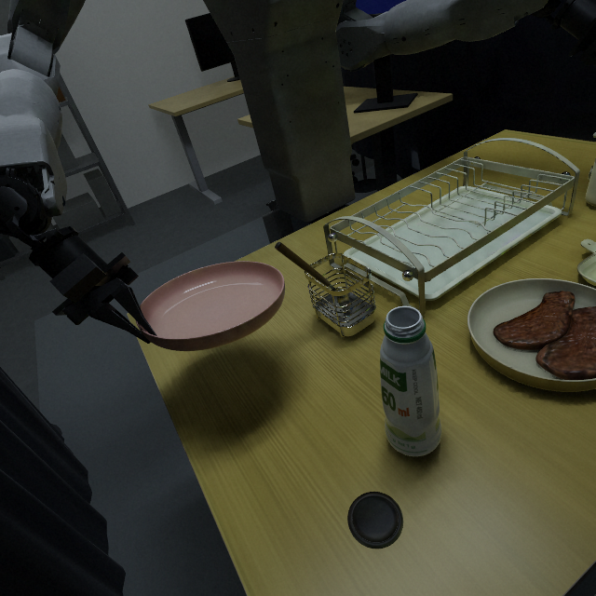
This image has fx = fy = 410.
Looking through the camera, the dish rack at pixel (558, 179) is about 80.2 cm away.
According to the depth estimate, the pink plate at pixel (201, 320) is 57.1 cm from the camera.
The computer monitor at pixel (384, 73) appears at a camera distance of 169.7 cm.
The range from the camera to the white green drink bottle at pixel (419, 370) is 41.3 cm.
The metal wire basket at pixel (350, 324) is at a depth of 68.9 cm.
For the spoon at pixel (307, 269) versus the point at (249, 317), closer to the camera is the point at (249, 317).
